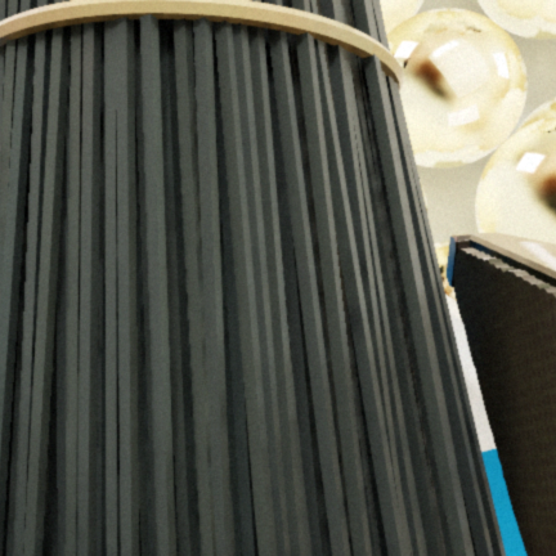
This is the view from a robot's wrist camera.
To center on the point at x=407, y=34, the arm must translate right.
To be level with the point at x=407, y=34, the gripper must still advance 0.099 metres.
